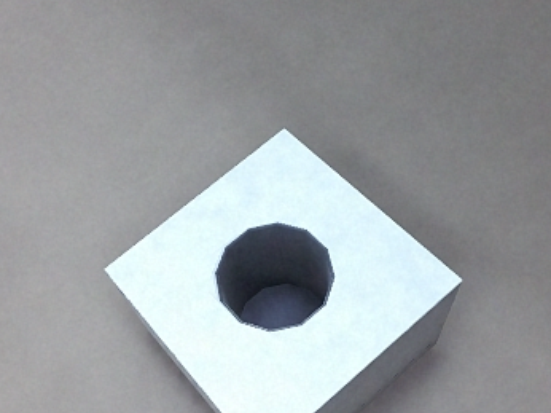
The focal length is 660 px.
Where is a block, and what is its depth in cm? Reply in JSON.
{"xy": [324, 334], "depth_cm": 13.3}
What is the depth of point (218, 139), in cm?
20.9
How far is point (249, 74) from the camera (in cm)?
21.9
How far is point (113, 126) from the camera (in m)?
0.219
